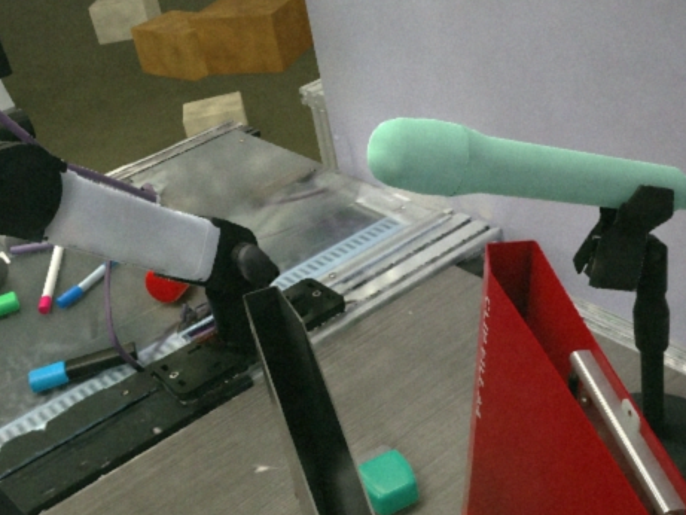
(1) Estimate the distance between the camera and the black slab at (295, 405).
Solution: Somewhere near 437 mm.
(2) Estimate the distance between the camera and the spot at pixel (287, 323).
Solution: Somewhere near 406 mm.
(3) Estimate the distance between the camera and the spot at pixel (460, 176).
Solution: Somewhere near 528 mm.
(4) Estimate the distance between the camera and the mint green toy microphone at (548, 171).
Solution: Somewhere near 548 mm.
